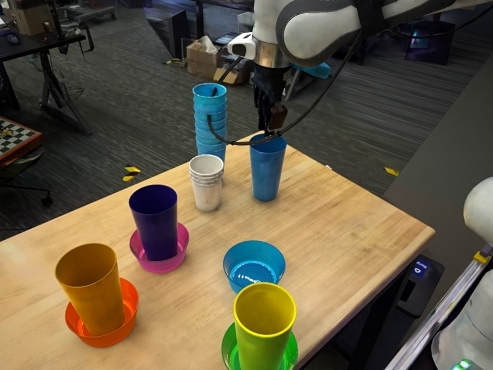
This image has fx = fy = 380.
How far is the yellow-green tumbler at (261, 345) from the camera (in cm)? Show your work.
Real span ≈ 6.9 cm
Edges: (237, 342), (285, 348)
Span in pixels = sqrt((285 - 237)^2 + (348 - 342)^2) = 48 px
Depth = focal length * real span / span in pixels = 380 * 6.9 / 48 = 54.6 cm
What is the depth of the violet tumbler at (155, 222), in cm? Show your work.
Real span ≈ 7.9 cm
Edges: (135, 223), (177, 222)
Span in pixels = sqrt((177 - 135)^2 + (223 - 222)^2) = 42 px
Depth = focal length * real span / span in pixels = 380 * 7.9 / 42 = 71.5 cm
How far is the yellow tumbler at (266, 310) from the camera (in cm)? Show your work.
Real span ≈ 8.7 cm
Edges: (233, 310), (296, 310)
Span in pixels = 296 - 233 = 63 px
Depth = focal length * real span / span in pixels = 380 * 8.7 / 63 = 52.5 cm
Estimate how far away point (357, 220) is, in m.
0.900
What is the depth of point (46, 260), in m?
0.780
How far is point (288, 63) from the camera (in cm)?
71.3
